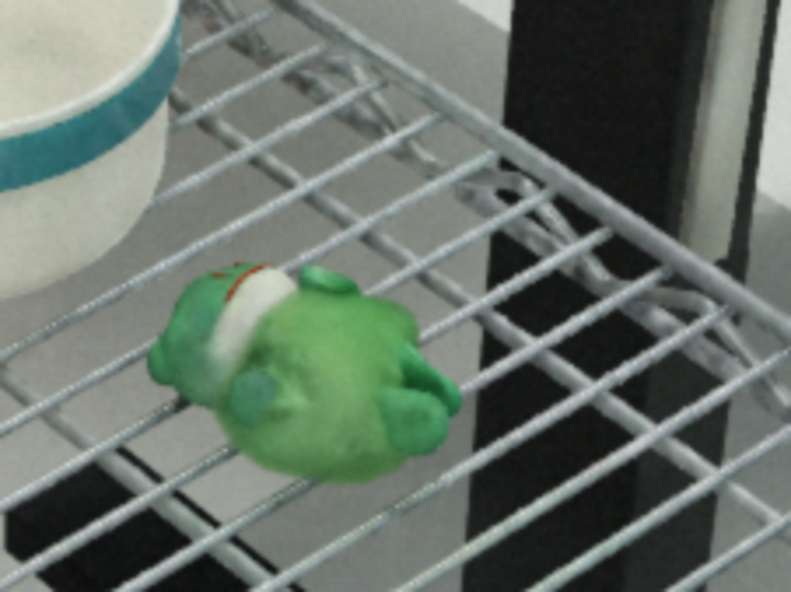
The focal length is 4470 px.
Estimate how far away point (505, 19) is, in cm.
239.0
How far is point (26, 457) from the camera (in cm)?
211.7
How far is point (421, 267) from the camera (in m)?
1.092
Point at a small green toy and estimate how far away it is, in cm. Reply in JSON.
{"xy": [246, 355], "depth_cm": 102.3}
